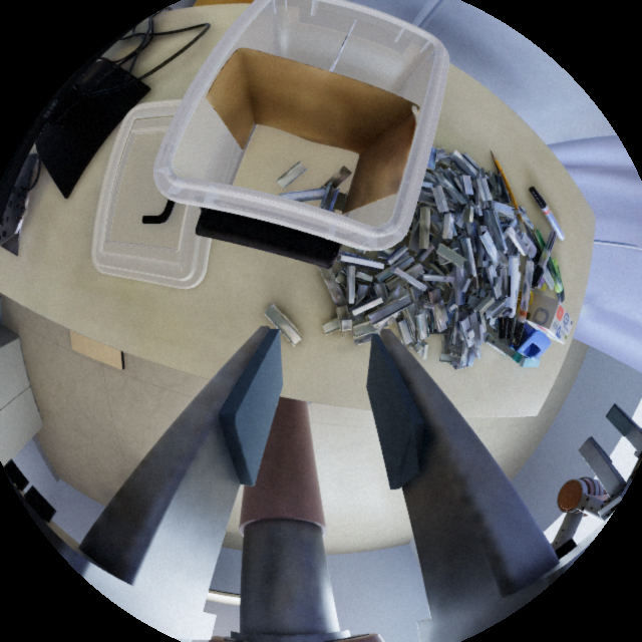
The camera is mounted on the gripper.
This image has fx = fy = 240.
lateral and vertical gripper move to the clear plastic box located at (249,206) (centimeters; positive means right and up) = (-4.5, +6.2)
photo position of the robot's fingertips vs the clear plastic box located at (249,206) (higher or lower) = lower
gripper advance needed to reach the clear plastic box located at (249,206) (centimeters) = 7.0
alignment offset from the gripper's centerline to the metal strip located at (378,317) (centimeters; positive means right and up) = (+5.8, -4.0)
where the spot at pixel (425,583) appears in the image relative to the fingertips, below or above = below
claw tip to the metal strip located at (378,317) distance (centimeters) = 19.2
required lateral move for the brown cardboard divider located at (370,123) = right
